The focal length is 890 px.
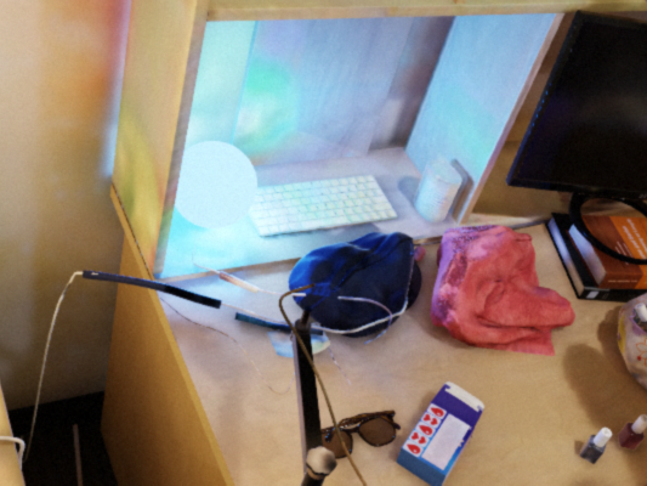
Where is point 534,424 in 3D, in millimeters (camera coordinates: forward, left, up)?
(1383, -329, -283)

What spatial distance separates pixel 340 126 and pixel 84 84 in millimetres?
490

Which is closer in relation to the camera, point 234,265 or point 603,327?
point 234,265

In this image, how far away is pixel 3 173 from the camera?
1461mm

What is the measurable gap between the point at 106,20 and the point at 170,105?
0.744 feet

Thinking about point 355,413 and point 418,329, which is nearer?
point 355,413

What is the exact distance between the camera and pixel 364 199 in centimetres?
164.6

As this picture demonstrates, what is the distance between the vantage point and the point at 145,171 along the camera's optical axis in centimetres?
136.1

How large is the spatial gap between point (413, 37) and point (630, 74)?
395 millimetres

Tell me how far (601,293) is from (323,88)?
2.054ft

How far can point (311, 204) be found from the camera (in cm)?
159.9

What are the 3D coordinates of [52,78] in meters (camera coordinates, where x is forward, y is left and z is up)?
(1.372, 0.417, 0.253)

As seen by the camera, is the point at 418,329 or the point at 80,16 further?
the point at 418,329

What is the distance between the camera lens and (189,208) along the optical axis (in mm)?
1428

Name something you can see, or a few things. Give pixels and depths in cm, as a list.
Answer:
- white cylinder (429,193): 163.0 cm
- red towel (482,265): 144.0 cm
- white keyboard (307,203): 159.9 cm
- pale blue disc (204,176): 140.6 cm
- monitor (603,135): 151.7 cm
- black book (562,239): 169.8 cm

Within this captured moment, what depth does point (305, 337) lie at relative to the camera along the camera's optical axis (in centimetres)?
116.8

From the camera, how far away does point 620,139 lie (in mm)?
1526

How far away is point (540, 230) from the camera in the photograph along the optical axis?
5.724 ft
